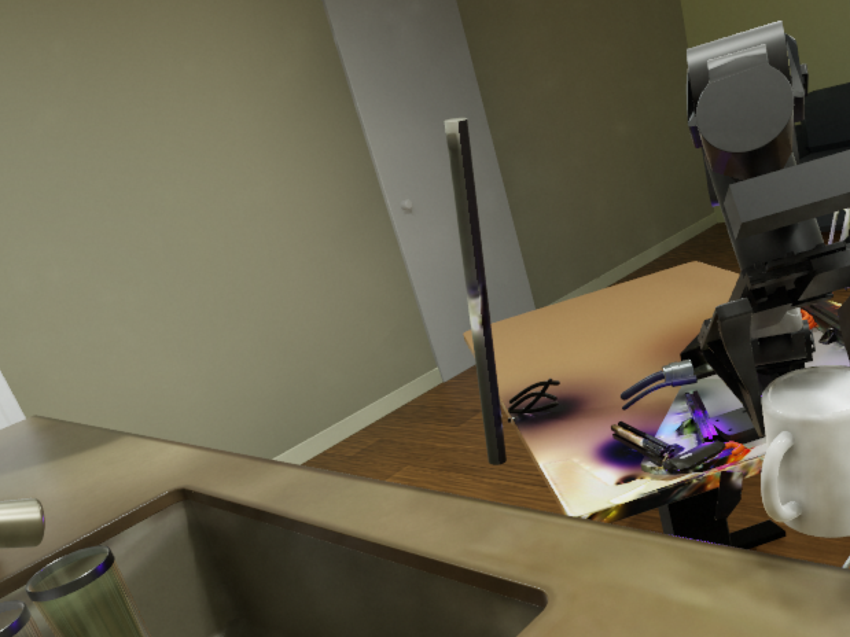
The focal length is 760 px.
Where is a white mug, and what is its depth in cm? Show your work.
Pixel: (849, 472)
Endpoints: (819, 365), (827, 537)
Span in pixels = √((827 - 819)² + (537 - 365)²) = 172 px
True span ≈ 12.3 cm
Distance from the camera = focal length × true span / span in pixels = 760 × 12.3 / 172 = 54.3 cm
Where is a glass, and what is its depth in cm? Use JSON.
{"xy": [83, 607], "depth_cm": 87.8}
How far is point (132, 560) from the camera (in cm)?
105.4
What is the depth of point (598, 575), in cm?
61.5
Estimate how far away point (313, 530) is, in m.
0.854
